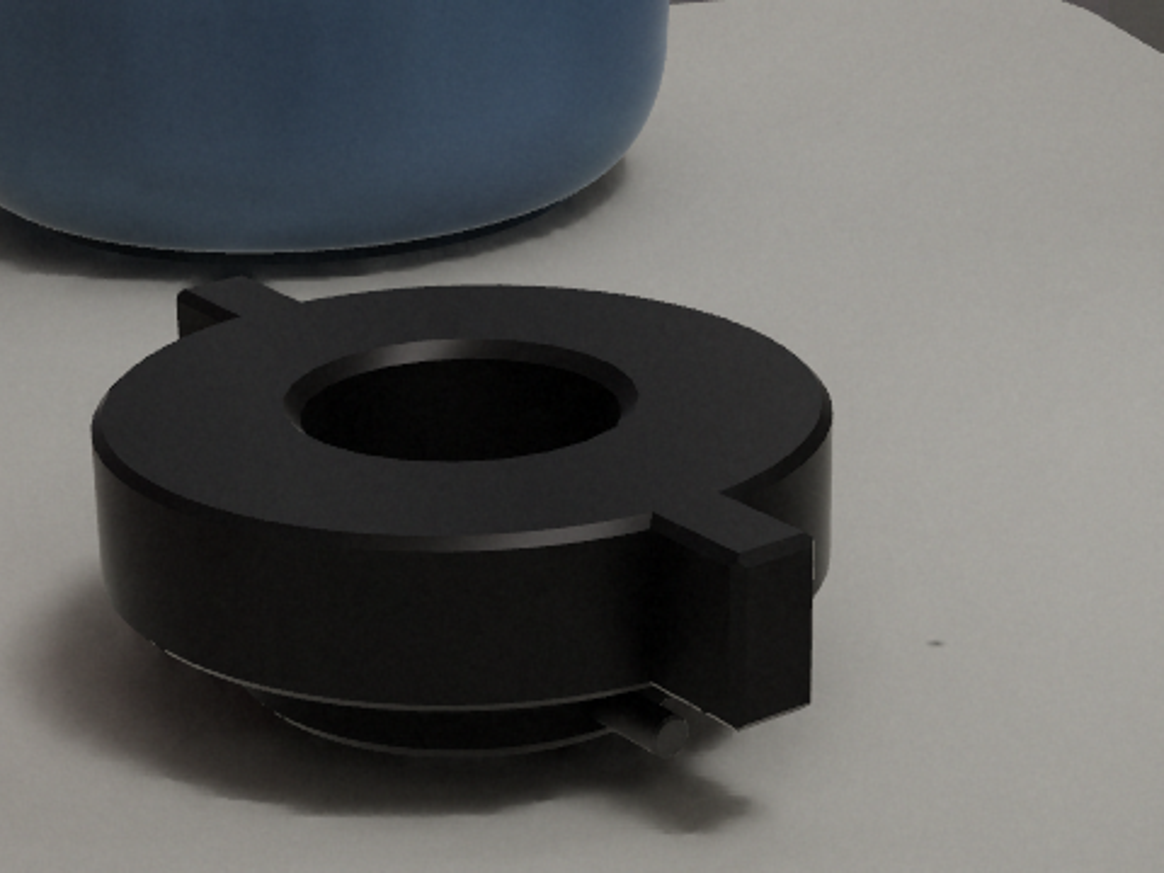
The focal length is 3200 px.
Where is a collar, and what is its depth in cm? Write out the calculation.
Location: (638, 461)
Edges: (97, 510), (831, 530)
Size in pixels = sqrt((831 - 97)^2 + (530 - 510)^2) = 734 px
Actual size ≈ 6.5 cm
Depth = focal length * actual size / size in pixels = 3200 * 6.5 / 734 = 28.3 cm
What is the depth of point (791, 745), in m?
0.285
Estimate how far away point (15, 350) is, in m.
0.396
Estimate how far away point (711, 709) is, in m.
0.264
